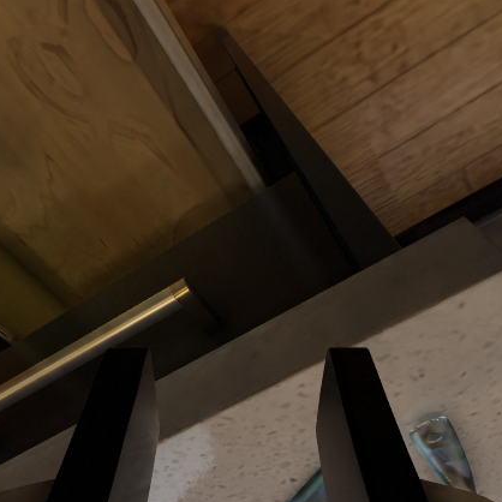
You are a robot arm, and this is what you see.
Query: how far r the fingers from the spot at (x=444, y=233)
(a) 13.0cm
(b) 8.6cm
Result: a
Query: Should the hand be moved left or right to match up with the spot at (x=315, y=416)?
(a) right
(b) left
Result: a
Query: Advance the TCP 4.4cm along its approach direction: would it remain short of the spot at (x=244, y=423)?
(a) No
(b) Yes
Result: b
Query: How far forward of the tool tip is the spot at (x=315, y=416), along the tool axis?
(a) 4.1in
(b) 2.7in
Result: b
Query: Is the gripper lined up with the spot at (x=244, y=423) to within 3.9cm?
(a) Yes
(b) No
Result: b
